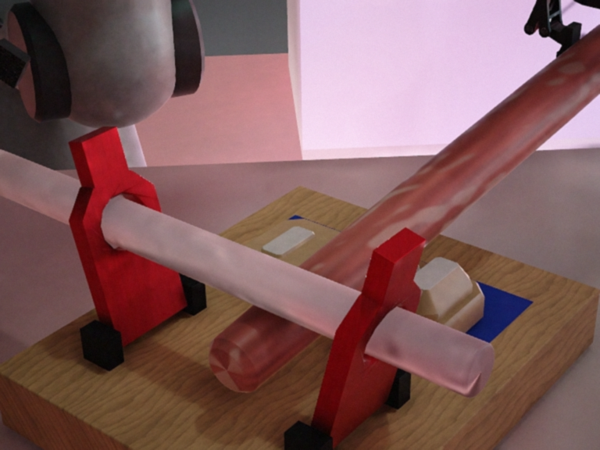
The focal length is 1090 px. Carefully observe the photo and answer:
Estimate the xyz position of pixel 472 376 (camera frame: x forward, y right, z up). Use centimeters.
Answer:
(40.6, 6.4, -5.6)

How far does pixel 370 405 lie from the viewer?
46.9cm

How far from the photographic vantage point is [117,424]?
0.480 metres

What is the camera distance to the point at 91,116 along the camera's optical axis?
942 millimetres

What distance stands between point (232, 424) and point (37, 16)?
541mm

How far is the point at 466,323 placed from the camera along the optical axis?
53.1 centimetres

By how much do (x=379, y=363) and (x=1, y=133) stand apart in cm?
84.6

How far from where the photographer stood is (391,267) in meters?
0.404

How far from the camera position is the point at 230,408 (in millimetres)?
488

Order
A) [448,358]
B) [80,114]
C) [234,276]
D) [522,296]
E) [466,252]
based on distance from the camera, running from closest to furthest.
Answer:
[448,358]
[234,276]
[522,296]
[466,252]
[80,114]

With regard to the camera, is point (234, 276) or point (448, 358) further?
point (234, 276)

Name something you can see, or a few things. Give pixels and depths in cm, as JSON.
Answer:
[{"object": "pale rod", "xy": [314, 307], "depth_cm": 44.2}]

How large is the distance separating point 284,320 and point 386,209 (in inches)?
3.45

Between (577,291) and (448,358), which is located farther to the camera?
(577,291)

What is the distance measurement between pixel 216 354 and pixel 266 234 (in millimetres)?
140

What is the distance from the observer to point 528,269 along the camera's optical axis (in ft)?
1.922

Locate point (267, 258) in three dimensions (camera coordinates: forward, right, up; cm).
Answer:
(46.5, -1.4, -1.4)

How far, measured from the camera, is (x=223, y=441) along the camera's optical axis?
1.537ft
